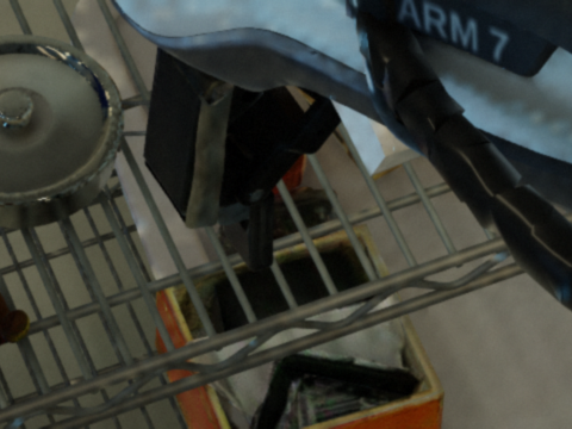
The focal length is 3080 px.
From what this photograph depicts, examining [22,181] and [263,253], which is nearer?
[263,253]

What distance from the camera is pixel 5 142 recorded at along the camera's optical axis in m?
1.42

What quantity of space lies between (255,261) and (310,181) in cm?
99.2

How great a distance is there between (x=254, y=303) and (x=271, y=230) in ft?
2.90

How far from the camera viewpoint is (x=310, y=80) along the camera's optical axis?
0.67m

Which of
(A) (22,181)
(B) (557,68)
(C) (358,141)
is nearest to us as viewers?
(B) (557,68)

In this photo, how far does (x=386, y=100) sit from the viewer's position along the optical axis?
60.8 cm

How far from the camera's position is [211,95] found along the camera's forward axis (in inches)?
35.57

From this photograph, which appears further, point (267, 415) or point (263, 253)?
point (267, 415)

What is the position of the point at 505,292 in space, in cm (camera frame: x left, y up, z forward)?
(-13.7, -4.9, 192.0)

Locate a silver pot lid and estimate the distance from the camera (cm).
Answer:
(25,136), 142.4 cm

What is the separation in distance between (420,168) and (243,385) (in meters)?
0.24

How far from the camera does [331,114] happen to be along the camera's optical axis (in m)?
0.93

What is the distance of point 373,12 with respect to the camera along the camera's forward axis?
62.5 centimetres

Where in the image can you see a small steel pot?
[70,206]

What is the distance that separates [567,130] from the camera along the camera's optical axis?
0.59m

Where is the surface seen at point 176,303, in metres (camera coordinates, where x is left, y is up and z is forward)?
(0.065, -0.053, 1.844)

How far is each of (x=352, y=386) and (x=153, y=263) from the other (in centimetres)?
17.1

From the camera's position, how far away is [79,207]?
1432 millimetres
